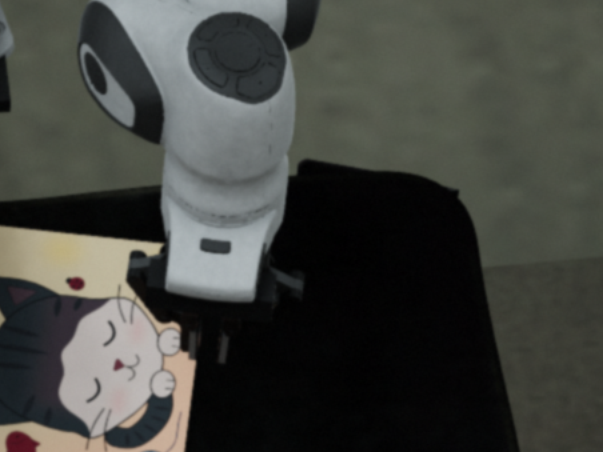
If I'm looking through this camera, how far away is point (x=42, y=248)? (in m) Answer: about 3.89 m
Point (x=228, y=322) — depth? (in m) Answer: about 3.71 m
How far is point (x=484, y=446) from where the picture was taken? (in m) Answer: about 3.81 m
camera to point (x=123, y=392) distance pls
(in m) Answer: about 3.81 m
